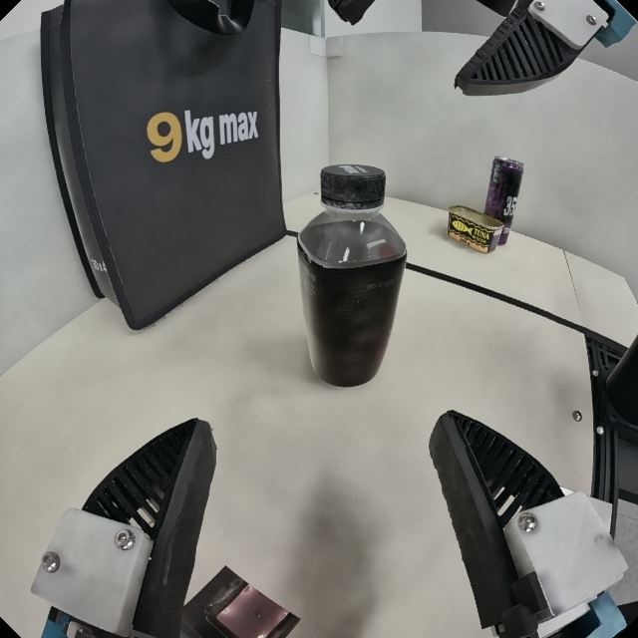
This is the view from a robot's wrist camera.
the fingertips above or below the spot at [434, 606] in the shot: above
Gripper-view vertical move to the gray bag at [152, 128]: up
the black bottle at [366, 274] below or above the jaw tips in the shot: above
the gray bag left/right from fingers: left 16 centimetres
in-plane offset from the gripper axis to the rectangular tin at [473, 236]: right 25 centimetres, then up 4 centimetres
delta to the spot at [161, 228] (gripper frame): left 16 centimetres, then up 7 centimetres, then forward 19 centimetres
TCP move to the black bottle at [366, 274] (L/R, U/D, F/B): right 2 centimetres, then up 5 centimetres, then forward 8 centimetres
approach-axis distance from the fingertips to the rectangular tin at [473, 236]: 37 centimetres
